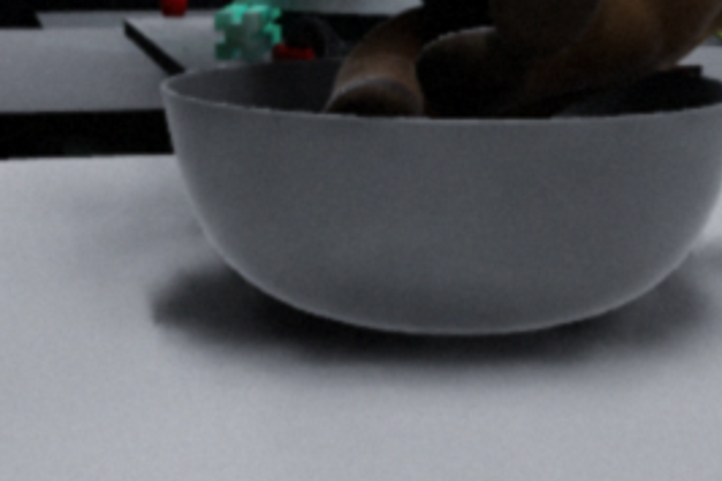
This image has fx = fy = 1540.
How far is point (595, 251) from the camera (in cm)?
39.9
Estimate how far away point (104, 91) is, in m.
0.886
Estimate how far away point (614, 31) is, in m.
0.433
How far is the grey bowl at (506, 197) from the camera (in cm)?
42.0
